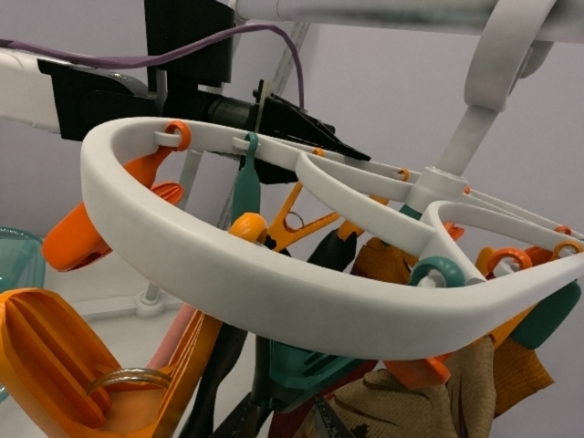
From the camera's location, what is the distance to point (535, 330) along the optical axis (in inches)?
6.06

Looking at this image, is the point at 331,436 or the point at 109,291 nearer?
the point at 331,436

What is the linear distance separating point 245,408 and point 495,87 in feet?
0.51

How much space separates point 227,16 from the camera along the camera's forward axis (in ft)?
0.70

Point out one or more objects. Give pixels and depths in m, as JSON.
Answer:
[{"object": "white clip hanger", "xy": [321, 338], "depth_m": 0.036}]

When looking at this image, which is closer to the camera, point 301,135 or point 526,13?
point 526,13

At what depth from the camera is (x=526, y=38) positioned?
90mm

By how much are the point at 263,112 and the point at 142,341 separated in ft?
1.71

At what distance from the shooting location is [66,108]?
0.21 m

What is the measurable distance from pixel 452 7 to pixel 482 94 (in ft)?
0.15

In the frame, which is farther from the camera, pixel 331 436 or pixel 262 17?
pixel 262 17

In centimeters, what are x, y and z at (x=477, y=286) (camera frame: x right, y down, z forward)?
(3.4, 1.3, 4.6)

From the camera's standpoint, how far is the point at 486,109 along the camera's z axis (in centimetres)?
11.8

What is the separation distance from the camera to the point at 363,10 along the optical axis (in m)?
0.16

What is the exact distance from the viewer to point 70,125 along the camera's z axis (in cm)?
21.3

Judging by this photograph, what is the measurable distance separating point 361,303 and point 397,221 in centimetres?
5.2

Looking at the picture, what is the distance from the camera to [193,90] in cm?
24.7

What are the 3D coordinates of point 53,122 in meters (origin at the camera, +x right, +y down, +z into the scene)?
(-0.199, -0.080, 0.209)
